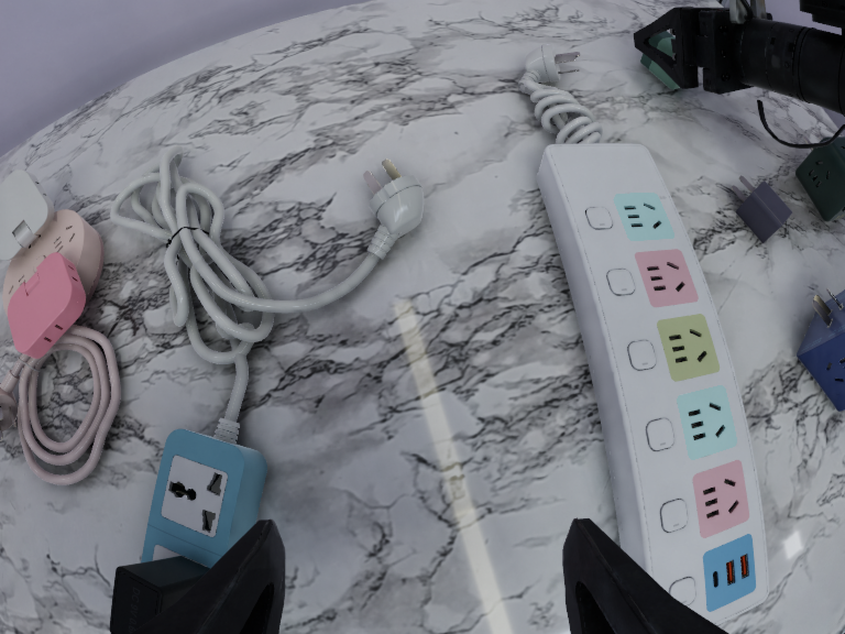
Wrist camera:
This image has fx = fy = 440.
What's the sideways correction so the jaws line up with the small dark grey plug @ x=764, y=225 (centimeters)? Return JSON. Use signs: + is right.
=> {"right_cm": 25.3}
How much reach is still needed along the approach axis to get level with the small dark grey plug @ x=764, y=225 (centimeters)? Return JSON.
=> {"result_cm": 19.4}
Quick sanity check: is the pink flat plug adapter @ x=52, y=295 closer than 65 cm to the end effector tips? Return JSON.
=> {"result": true}
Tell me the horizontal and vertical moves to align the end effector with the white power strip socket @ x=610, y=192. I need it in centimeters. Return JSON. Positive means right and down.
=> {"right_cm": 11.4, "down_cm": -4.9}
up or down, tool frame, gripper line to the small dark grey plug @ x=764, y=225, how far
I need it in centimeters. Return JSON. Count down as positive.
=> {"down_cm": -3.8}
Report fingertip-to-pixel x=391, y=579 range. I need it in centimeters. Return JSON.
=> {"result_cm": 13.2}
